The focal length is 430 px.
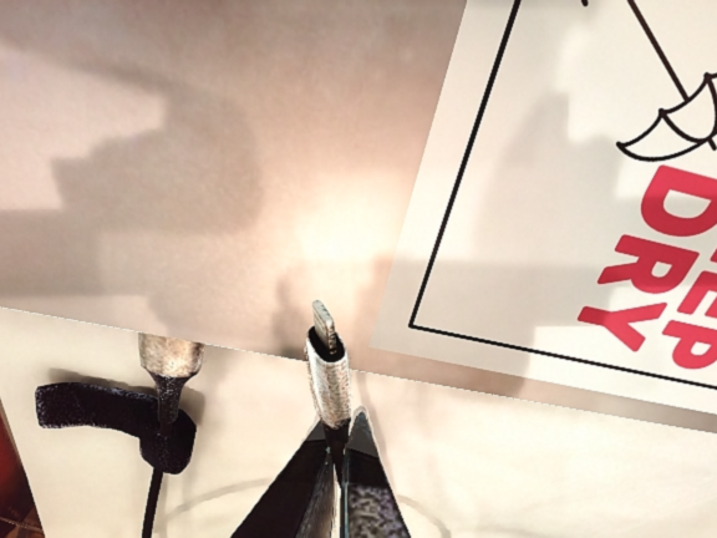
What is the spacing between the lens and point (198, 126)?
0.243 feet

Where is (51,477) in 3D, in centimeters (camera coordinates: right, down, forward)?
(-10.4, 7.1, 15.2)

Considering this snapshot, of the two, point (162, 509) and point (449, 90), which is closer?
point (449, 90)

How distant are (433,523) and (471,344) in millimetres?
101

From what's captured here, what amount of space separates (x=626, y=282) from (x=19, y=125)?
115 mm

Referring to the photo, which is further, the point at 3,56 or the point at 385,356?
the point at 385,356

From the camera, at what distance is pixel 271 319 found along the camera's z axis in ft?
0.299

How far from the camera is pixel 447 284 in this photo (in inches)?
3.37

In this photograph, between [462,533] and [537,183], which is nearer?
[537,183]

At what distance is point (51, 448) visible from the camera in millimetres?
145

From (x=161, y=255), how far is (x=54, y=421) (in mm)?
80

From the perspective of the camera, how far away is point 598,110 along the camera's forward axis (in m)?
0.069

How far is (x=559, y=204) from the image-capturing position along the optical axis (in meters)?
0.077

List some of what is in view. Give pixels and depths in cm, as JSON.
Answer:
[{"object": "cable plug", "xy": [323, 349], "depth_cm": 7.3}, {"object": "black charging cable", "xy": [147, 534], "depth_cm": 14.2}]

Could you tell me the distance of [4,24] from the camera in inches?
2.70

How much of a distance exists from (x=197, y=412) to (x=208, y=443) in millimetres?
14

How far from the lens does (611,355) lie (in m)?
0.092

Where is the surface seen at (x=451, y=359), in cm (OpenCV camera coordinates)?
(2.1, 2.0, 9.4)
